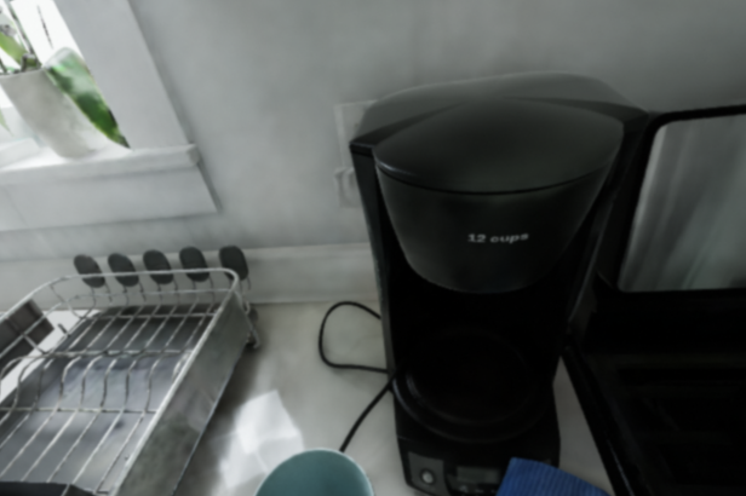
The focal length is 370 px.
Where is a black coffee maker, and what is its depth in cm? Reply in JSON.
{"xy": [480, 340], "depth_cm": 44.2}
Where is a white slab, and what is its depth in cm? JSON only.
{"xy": [21, 151], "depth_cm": 55.2}
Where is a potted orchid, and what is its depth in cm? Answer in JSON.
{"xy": [70, 98], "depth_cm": 45.2}
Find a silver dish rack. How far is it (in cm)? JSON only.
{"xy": [174, 359], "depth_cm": 53.8}
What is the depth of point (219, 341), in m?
0.44
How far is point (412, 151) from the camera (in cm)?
23.3
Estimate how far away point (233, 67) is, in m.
0.43
